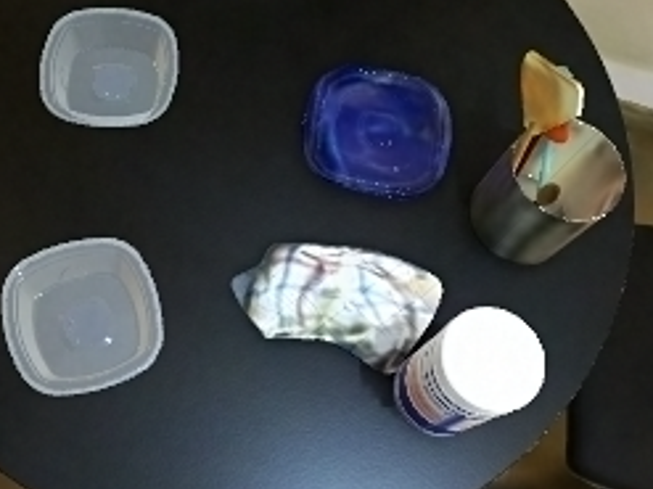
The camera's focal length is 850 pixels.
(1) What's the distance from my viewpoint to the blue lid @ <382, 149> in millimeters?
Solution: That's 1159 millimeters.
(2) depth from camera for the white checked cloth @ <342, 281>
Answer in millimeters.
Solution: Close to 1075 millimeters.
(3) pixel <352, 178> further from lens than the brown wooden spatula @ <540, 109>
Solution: Yes
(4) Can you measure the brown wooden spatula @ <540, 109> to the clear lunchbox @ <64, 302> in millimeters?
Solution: Somewhere around 602 millimeters.
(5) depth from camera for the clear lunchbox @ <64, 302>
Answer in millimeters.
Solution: About 1027 millimeters.
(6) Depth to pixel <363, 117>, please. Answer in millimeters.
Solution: 1167 millimeters or so.
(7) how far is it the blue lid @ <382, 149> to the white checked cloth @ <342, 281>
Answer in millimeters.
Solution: Straight line: 201 millimeters.
